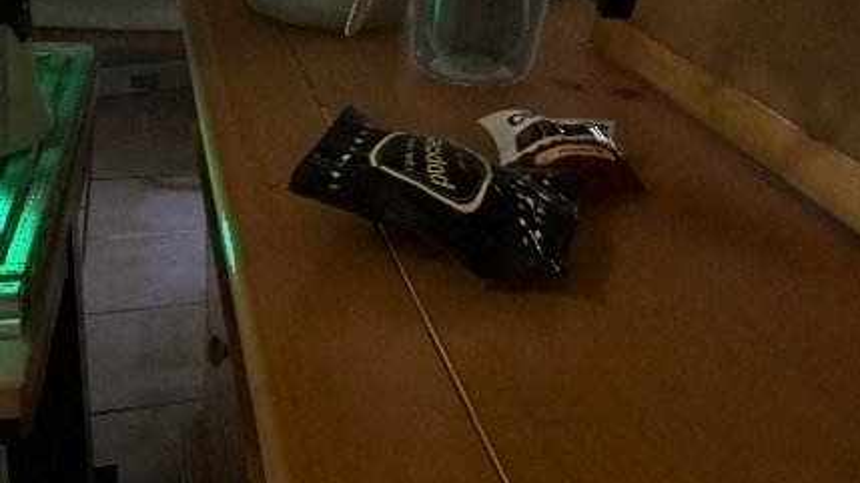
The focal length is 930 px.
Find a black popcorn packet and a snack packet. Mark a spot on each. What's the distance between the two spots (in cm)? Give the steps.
Black popcorn packet: at (518, 217), depth ~ 50.9 cm
Snack packet: at (564, 151), depth ~ 60.9 cm
Gap in the image plane ~ 4.5 cm
Depth gap = 60.9 - 50.9 = 10.0 cm
Straight-line distance = sqrt(gap in the image plane**2 + depth gap**2) = sqrt(4.5**2 + 10.0**2) = 11.0 cm
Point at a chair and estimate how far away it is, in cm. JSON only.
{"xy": [137, 11], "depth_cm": 220.4}
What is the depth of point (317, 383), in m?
0.403
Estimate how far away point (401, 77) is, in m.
0.789
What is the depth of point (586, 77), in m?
0.857
